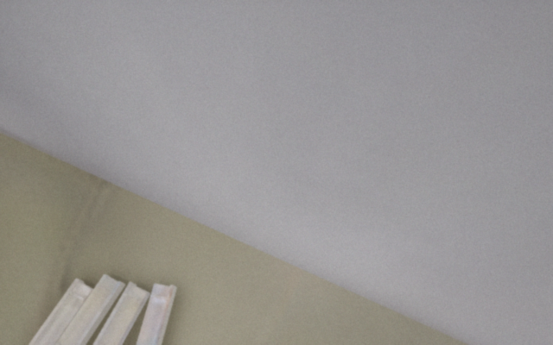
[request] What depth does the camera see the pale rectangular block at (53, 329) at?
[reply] 5.6in
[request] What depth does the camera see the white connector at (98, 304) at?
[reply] 5.8in
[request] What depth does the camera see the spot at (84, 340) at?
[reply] 5.6in
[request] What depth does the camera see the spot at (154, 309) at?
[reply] 5.7in
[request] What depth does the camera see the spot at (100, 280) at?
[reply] 5.9in
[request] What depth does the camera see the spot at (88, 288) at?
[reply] 5.8in
